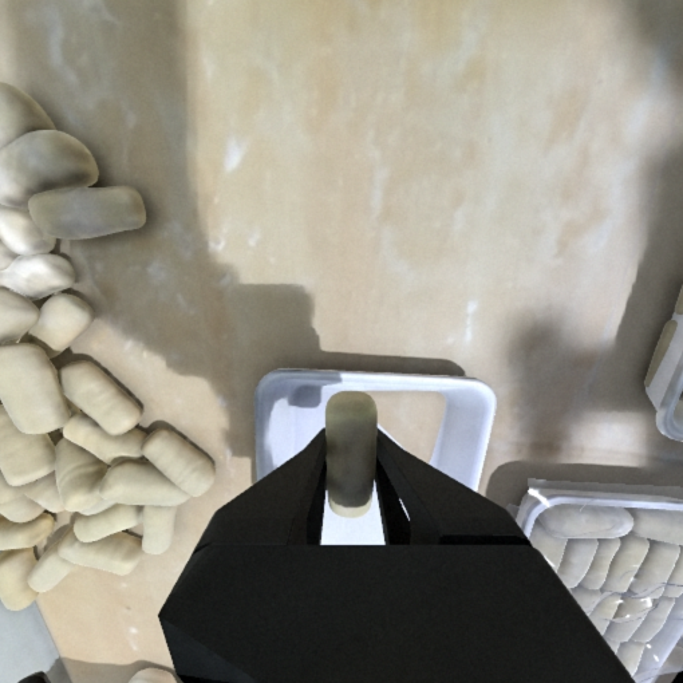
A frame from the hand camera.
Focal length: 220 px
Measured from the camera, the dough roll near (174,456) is 182 mm away.
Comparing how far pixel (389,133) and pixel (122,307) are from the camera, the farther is pixel (122,307).
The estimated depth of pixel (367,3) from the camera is 125 mm.
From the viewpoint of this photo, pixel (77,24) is 130 mm away.
